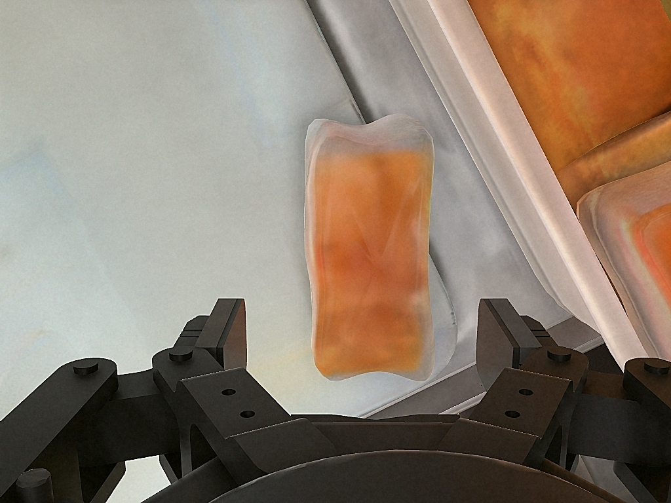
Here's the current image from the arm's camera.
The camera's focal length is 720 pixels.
1. Is it the spot at pixel (368, 462) or the small orange pork block @ (362, 255) that's closer to the camera?
The spot at pixel (368, 462)
2. What is the distance between the camera and the white plastic tub @ (539, 225)?
26.8cm
3. How far back from the lens is the spot at pixel (97, 377)?
14.2cm
4. Distance from camera to the spot at pixel (109, 152): does it exceed 20cm? Reply YES or NO.
YES
5. how much behind the spot at pixel (230, 454) is the spot at pixel (280, 88)
17.2cm
6. Answer this for the image: the spot at pixel (191, 186) closer to the camera than the spot at pixel (352, 140)? Reply YES or NO.
NO
7. Calculate the distance from the spot at pixel (280, 88) to the spot at pixel (191, 186).
5.3cm
